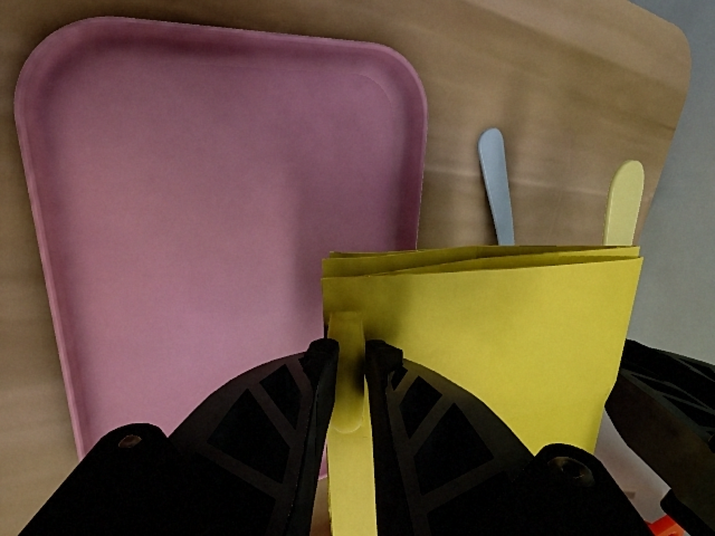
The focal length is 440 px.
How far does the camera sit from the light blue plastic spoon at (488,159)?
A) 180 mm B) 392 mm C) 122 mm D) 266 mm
D
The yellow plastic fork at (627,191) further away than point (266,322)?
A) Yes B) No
B
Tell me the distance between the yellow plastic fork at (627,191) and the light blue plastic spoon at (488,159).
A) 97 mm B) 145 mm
A
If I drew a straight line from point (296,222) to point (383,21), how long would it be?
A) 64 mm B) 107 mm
B
